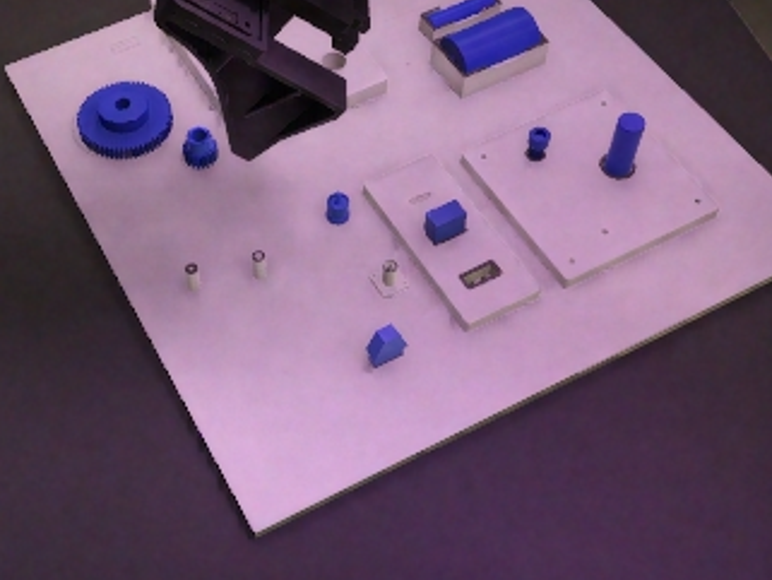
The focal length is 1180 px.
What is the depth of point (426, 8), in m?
0.829
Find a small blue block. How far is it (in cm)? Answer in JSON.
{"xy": [381, 345], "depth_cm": 64.3}
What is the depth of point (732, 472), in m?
0.618
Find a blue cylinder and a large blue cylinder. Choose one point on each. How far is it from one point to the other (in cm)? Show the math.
Blue cylinder: at (619, 145), depth ≈ 69.9 cm
Large blue cylinder: at (520, 34), depth ≈ 76.8 cm
Gap across the image ≈ 8.7 cm
Depth gap = 76.8 − 69.9 = 6.9 cm
Straight-line distance = √(gap across the image² + depth gap²) = √(8.7² + 6.9²) = 11.1 cm
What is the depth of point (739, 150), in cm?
73.6
